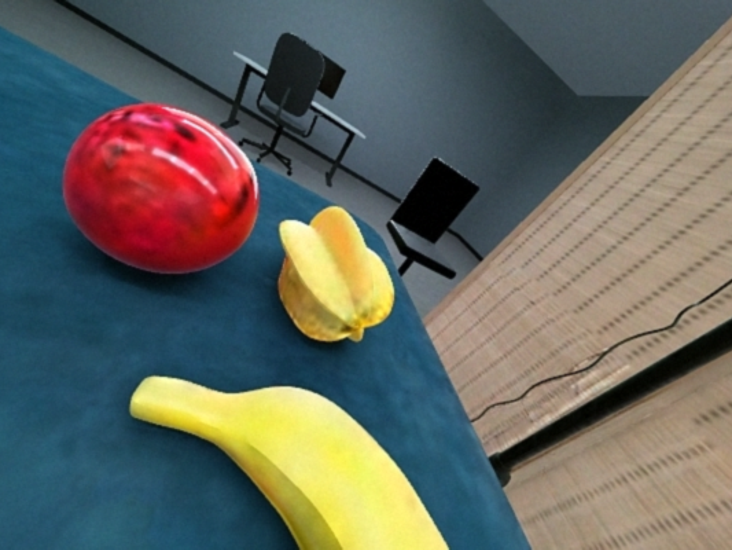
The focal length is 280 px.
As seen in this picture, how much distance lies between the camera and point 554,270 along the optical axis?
2.521 feet

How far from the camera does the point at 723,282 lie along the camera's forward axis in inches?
20.98

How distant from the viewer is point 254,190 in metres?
0.13

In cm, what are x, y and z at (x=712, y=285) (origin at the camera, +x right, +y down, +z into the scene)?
(57.6, 1.7, 54.1)

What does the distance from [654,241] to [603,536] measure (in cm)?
55.8

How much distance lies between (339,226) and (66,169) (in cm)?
11.9

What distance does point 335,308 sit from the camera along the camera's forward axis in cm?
13.4

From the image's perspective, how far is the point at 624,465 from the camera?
54.9cm

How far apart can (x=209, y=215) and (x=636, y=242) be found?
833 millimetres

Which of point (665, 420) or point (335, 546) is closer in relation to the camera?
point (335, 546)

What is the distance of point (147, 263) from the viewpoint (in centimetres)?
10.5

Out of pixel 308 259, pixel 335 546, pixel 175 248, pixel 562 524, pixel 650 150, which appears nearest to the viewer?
pixel 335 546

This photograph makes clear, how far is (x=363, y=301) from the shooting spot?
0.453 ft

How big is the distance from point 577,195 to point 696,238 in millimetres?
275

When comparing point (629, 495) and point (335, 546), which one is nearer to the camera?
point (335, 546)

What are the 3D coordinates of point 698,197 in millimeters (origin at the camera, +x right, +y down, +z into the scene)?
(628, -150, 612)

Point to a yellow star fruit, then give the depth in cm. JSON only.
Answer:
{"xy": [341, 293], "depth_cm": 14.0}

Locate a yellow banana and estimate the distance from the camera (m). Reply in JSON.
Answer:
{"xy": [338, 481], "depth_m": 0.078}

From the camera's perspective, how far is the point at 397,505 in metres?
0.08
